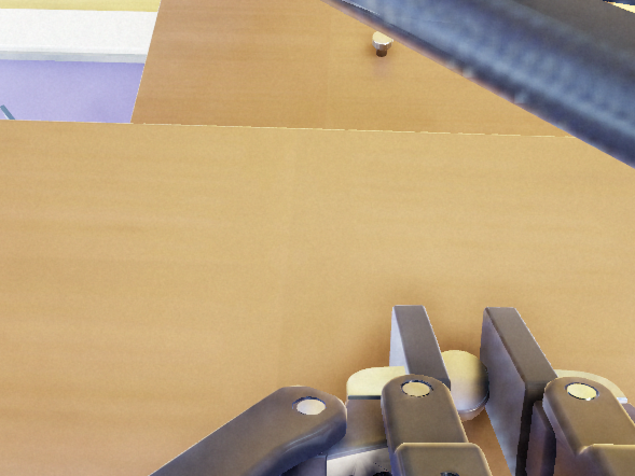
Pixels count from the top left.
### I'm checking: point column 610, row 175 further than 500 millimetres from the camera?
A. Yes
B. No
B

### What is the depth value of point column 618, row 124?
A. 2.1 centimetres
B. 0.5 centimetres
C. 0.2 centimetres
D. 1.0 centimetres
A

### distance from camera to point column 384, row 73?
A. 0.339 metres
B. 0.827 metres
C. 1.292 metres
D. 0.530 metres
D

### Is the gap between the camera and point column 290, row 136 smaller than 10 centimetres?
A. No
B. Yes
A

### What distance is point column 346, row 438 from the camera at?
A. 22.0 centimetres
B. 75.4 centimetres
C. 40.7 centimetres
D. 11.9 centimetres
D

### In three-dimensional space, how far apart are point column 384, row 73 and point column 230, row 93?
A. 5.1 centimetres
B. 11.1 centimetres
B

